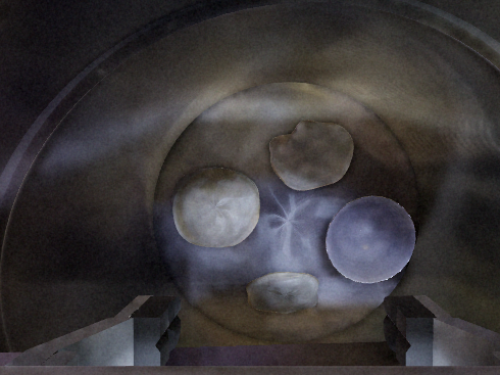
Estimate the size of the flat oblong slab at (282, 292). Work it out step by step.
True size: about 12.4 cm
Endpoints: (247, 292), (317, 292)
Apparent size = 317 - 247 = 70 px
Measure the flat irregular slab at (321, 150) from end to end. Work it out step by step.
True size: about 13.9 cm
Endpoints: (271, 163), (352, 143)
Apparent size = sqrt((352 - 271)^2 + (163 - 143)^2) = 83 px
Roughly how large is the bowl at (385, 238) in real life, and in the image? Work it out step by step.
True size: about 14.5 cm
Endpoints: (325, 239), (416, 239)
Apparent size = 416 - 325 = 91 px
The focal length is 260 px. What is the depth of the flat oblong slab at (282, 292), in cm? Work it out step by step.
Distance from the camera = focal length * true size / apparent size = 260 * 12.4 / 70 = 46.1 cm
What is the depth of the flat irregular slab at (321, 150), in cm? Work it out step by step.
Distance from the camera = focal length * true size / apparent size = 260 * 13.9 / 83 = 43.5 cm
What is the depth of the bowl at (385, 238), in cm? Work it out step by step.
Distance from the camera = focal length * true size / apparent size = 260 * 14.5 / 91 = 41.4 cm
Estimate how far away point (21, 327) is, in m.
0.215
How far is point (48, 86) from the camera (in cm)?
15.5
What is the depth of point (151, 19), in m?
0.159
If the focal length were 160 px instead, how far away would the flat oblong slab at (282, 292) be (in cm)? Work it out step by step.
Distance from the camera = focal length * true size / apparent size = 160 * 12.4 / 70 = 28.3 cm
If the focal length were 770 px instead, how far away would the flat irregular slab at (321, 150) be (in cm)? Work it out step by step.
Distance from the camera = focal length * true size / apparent size = 770 * 13.9 / 83 = 129.0 cm
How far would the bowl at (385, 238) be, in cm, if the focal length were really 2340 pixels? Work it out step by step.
Distance from the camera = focal length * true size / apparent size = 2340 * 14.5 / 91 = 372.9 cm
